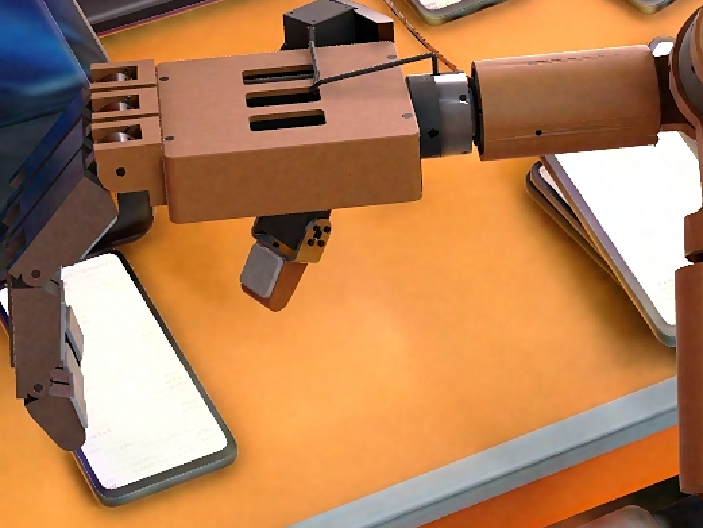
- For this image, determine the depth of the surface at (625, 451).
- Estimated at 156 cm.
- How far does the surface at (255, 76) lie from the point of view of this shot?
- 147 cm.
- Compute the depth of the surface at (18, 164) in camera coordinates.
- 156 cm, roughly.
